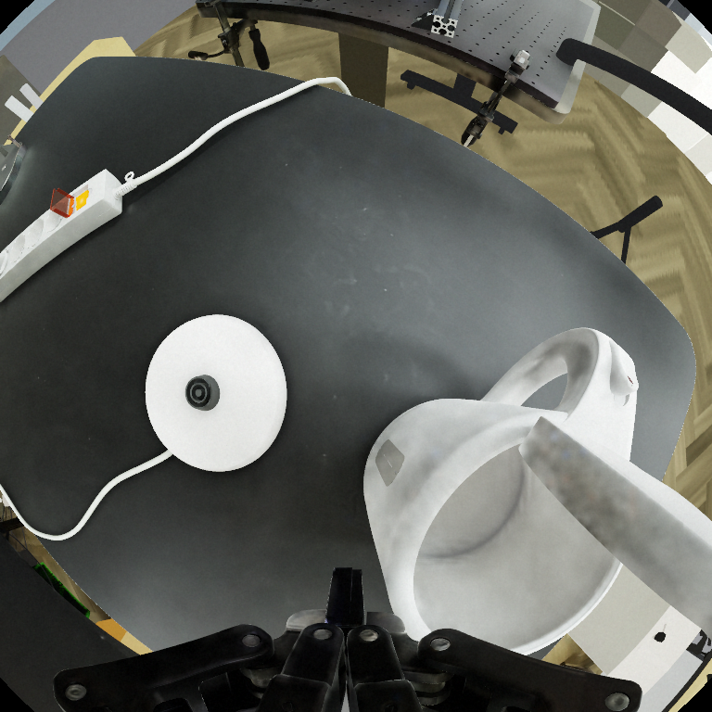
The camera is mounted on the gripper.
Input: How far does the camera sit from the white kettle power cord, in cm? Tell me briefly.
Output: Approximately 24.9 cm.
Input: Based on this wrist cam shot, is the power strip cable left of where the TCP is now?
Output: yes
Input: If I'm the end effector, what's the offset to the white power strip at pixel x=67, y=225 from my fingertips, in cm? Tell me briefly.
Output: Roughly 32.5 cm left, 25.2 cm up and 12.0 cm forward.
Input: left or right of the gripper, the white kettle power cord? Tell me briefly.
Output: The answer is left.
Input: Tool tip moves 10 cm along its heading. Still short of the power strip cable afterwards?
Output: yes
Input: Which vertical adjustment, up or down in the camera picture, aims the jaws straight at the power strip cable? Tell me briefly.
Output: Move the hand up.
